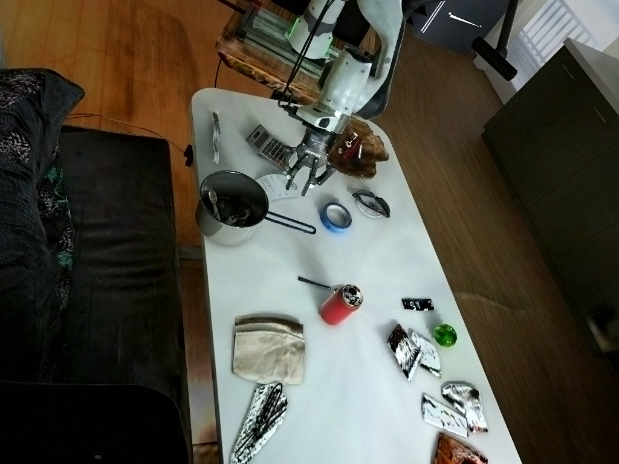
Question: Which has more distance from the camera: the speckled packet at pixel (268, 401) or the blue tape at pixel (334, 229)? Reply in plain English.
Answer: Between the blue tape at pixel (334, 229) and the speckled packet at pixel (268, 401), the greater distance from the camera belongs to the blue tape.

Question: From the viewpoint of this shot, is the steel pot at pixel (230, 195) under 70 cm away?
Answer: no

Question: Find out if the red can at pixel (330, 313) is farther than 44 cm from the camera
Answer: yes

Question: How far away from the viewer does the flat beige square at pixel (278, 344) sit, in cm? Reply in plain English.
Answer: From the viewpoint of this photo, the flat beige square at pixel (278, 344) is 97.0 cm away.

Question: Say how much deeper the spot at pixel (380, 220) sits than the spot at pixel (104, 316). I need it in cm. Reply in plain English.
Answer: The distance from the camera to the spot at pixel (380, 220) minus the distance to the spot at pixel (104, 316) comes out to 29.8 cm.

